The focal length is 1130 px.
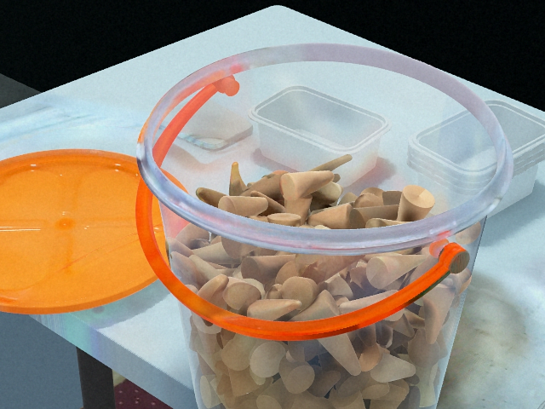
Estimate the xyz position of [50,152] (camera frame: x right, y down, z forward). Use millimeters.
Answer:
(-184, -43, 937)

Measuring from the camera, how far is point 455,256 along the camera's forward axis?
560 millimetres

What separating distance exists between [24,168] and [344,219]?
1.116ft

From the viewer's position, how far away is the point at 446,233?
566 millimetres

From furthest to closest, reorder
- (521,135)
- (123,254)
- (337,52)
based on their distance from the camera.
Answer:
(521,135)
(123,254)
(337,52)

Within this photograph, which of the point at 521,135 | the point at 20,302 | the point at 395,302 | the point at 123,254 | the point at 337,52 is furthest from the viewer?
the point at 521,135

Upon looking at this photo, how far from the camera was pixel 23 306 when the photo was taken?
0.77 meters

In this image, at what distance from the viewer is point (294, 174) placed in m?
0.71

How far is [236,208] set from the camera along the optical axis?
2.226 feet

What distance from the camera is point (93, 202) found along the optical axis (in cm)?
88.9

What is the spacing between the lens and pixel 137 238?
850 millimetres

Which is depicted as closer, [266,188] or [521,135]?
[266,188]

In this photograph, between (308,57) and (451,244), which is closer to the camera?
(451,244)

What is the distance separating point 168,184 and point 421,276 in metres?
0.14

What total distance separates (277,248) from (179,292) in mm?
87

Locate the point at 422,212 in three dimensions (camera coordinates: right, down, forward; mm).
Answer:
(90, 5, 677)

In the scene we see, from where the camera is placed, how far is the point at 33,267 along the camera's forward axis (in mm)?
819

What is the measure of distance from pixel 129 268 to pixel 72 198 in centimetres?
10.4

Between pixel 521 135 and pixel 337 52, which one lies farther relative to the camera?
pixel 521 135

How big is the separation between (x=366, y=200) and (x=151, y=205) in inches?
5.15

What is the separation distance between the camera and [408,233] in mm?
558

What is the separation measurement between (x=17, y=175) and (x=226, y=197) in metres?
0.30

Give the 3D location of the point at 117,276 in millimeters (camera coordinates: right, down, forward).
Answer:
(-111, 52, 812)
